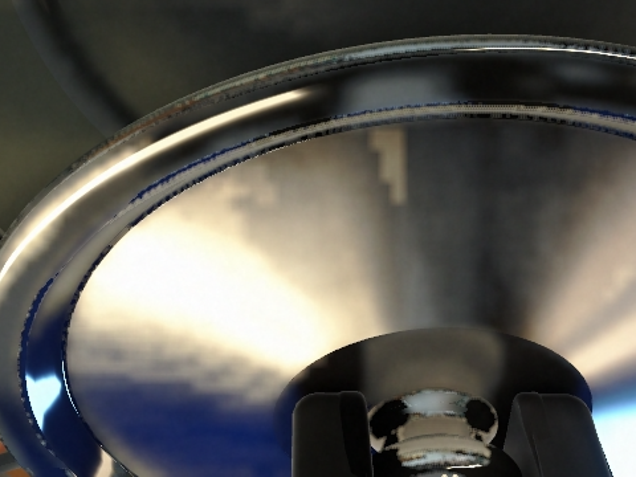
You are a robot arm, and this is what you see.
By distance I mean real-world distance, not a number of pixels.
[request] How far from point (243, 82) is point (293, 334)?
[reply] 3.1 cm
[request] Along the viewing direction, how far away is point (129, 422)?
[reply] 9.9 cm
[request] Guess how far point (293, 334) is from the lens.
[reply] 8.3 cm
